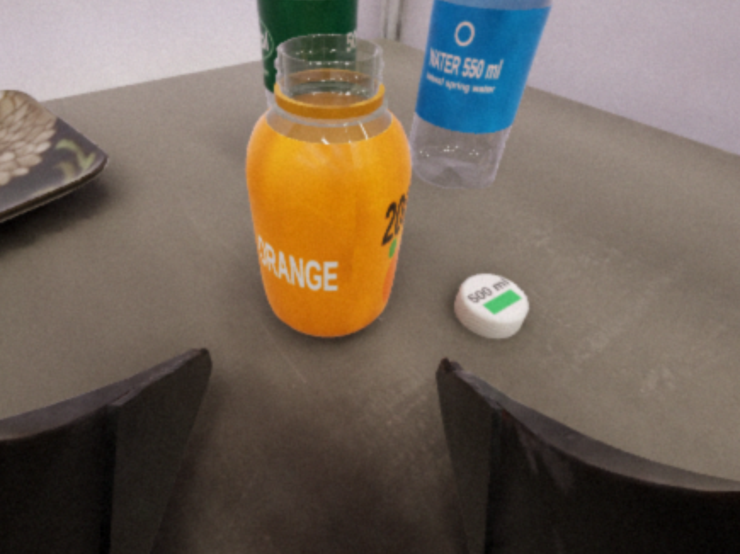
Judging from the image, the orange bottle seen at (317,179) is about 4.5 in long.
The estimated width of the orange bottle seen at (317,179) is 2.2 in.
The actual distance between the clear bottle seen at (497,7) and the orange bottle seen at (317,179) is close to 6.0 in.
